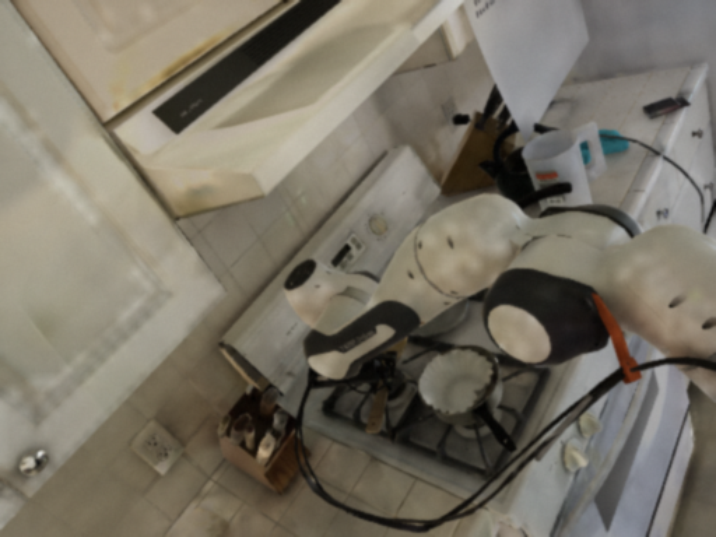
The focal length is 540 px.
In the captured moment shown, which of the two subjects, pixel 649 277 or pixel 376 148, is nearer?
pixel 649 277

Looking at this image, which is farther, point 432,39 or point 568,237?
point 432,39

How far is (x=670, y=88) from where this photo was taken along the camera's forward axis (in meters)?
1.61

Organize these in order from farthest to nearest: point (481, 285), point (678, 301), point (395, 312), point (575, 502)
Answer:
point (575, 502)
point (395, 312)
point (481, 285)
point (678, 301)

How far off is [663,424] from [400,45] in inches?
45.74

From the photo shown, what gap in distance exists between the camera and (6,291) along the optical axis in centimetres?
63.7

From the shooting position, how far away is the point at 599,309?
0.48 metres

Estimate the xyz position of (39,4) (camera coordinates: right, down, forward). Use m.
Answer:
(-0.375, -0.311, 0.635)

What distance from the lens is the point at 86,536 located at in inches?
40.69

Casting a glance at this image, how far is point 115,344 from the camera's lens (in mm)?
743

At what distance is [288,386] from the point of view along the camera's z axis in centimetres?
118.1

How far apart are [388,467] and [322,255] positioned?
0.50 metres

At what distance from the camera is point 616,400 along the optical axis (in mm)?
1127

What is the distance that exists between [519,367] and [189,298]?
66.2cm

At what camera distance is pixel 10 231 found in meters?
0.63

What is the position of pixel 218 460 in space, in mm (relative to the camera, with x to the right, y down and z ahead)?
(-320, 442, 1237)

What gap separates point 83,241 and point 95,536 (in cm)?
67.6
